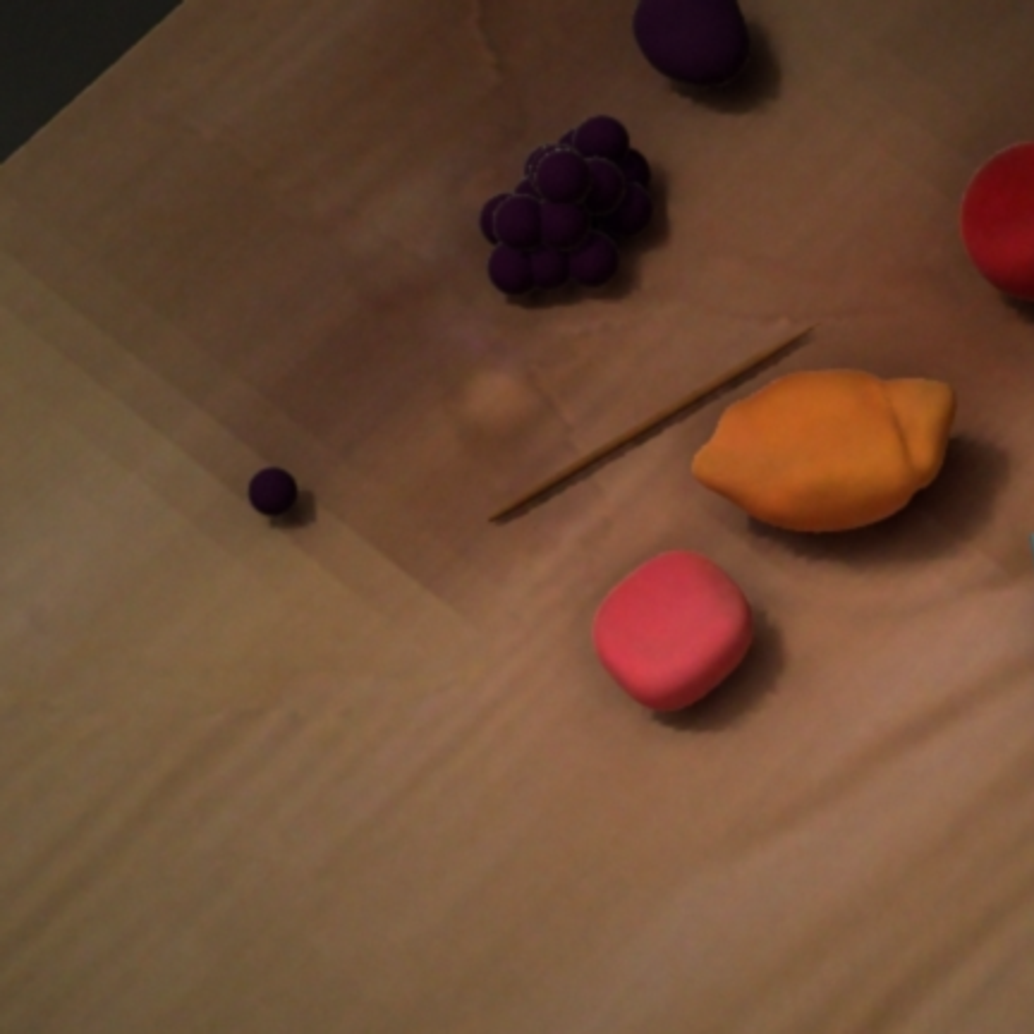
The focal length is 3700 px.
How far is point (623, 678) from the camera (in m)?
0.656
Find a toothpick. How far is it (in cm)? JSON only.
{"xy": [736, 374], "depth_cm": 69.3}
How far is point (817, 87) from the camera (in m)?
0.725
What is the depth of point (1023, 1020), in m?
0.640
